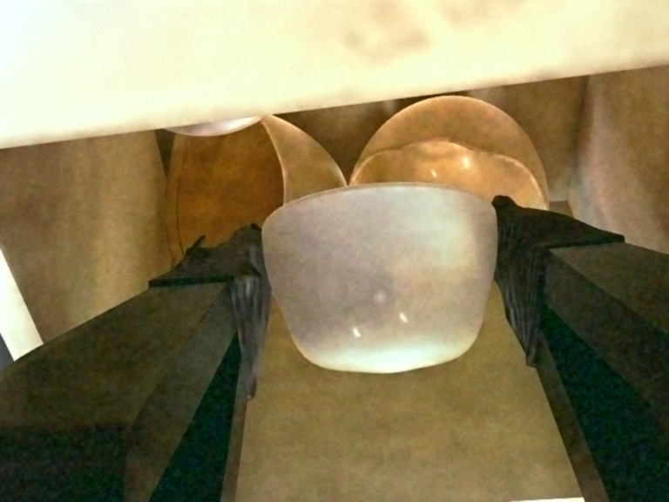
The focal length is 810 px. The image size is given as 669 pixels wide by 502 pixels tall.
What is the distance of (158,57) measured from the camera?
73mm

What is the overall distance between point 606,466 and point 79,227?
3.49 inches

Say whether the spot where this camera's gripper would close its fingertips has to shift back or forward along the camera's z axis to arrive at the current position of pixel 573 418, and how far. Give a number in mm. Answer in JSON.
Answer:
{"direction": "back", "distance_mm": 34}

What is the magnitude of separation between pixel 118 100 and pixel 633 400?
82mm

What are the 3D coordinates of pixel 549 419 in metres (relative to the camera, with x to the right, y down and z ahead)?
(0.042, 0.033, 0.159)

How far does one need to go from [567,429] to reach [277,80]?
0.072 m

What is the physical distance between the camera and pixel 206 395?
12.2cm

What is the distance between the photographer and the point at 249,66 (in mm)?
74

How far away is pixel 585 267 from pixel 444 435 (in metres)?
0.063

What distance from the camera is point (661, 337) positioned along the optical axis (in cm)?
8.3

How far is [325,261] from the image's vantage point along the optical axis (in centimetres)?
11.7

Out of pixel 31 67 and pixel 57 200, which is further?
pixel 57 200

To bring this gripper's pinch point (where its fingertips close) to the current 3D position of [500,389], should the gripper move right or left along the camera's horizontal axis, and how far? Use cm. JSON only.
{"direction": "right", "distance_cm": 2.7}

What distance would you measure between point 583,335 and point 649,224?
5.8cm

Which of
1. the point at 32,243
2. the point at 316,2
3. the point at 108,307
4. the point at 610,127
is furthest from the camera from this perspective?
the point at 610,127

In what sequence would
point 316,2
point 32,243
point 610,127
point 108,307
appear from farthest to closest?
point 610,127, point 108,307, point 32,243, point 316,2

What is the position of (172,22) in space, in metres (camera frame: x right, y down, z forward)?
(-0.014, -0.020, 0.071)

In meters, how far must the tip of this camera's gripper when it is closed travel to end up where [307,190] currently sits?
0.023

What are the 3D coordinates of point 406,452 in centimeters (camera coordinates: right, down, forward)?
(1.4, 3.9, 15.6)

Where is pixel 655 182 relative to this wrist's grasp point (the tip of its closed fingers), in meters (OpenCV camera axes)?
(0.052, -0.009, 0.001)

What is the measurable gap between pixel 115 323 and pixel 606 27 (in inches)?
2.62

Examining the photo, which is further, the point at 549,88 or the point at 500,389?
the point at 549,88

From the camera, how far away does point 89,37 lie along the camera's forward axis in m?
0.072

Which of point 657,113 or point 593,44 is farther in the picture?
point 657,113

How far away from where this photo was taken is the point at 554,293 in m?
0.115

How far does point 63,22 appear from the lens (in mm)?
71

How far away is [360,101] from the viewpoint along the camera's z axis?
77mm
